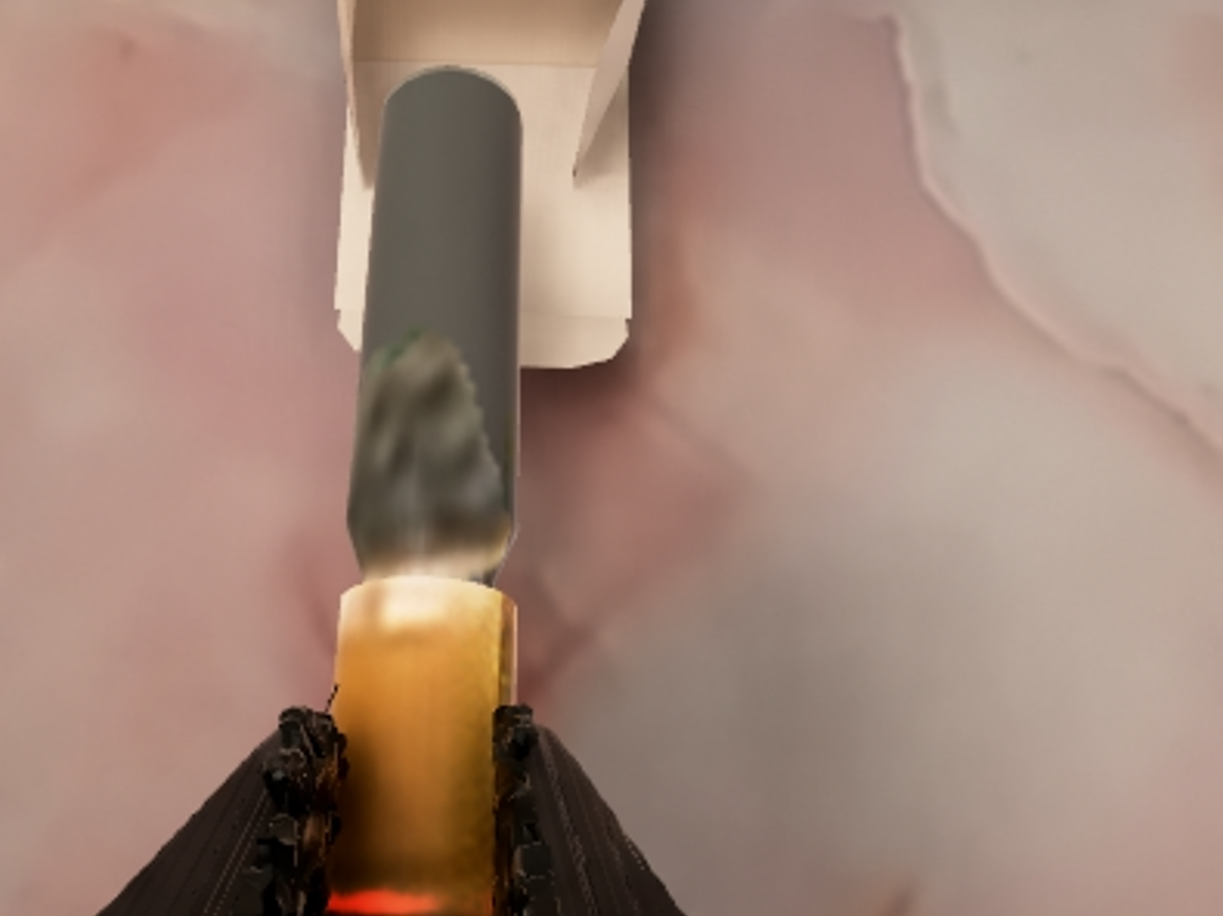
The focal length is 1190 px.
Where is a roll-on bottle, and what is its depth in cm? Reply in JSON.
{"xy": [462, 512], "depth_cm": 10.7}
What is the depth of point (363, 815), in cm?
9.5
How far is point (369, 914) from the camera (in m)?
0.091
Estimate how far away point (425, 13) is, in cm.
17.5
